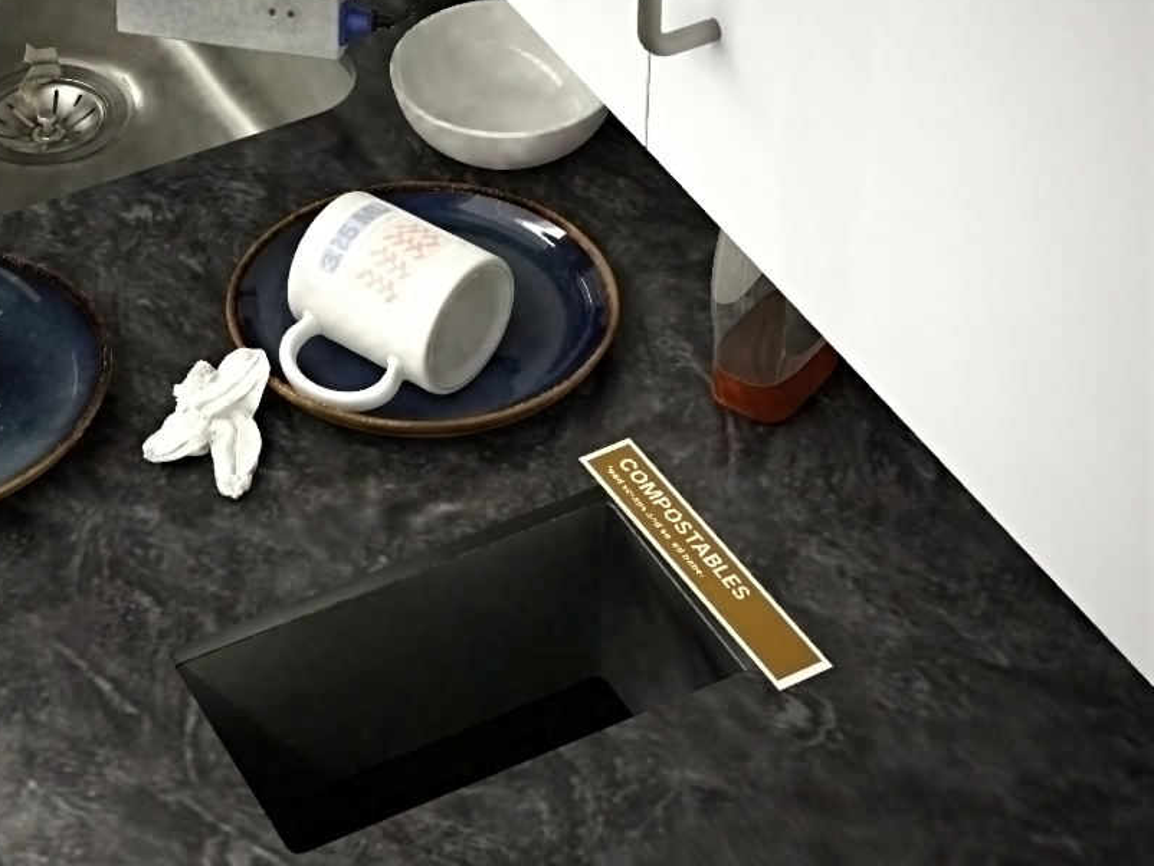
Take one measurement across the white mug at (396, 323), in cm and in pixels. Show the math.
Real size ≈ 11.8 cm
Opposite edges: (290, 271), (484, 366)
Size in the image = sqrt((484 - 290)^2 + (366 - 271)^2) = 216 px
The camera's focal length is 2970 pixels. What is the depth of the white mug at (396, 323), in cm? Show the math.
Depth = focal length * real size / size in the image = 2970 * 11.8 / 216 = 162.2 cm
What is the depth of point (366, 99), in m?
1.83
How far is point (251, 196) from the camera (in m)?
1.76
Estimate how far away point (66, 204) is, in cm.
175.9
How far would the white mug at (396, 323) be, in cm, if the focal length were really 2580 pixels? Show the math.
Depth = focal length * real size / size in the image = 2580 * 11.8 / 216 = 140.9 cm
